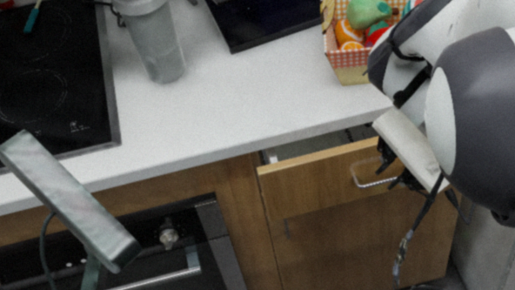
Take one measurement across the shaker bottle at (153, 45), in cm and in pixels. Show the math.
Physical size ≈ 7.9 cm
Endpoints: (136, 50), (178, 38)
Size in pixels = √((178 − 136)² + (50 − 38)²) = 44 px
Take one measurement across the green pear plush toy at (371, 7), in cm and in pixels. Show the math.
Physical size ≈ 7.7 cm
Endpoints: (348, 19), (386, 1)
Size in pixels = √((386 − 348)² + (19 − 1)²) = 42 px
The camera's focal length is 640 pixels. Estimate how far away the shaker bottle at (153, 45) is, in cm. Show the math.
Depth = focal length × physical size / size in pixels = 640 × 7.9 / 44 = 114.9 cm
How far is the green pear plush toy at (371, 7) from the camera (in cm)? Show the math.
Depth = focal length × physical size / size in pixels = 640 × 7.7 / 42 = 117.3 cm
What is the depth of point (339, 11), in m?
1.216
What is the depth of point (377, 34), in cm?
112.0
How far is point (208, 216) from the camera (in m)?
1.271
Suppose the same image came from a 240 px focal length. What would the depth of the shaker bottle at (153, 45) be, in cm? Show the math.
Depth = focal length × physical size / size in pixels = 240 × 7.9 / 44 = 43.1 cm
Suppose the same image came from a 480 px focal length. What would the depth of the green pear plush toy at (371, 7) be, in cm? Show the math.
Depth = focal length × physical size / size in pixels = 480 × 7.7 / 42 = 88.0 cm
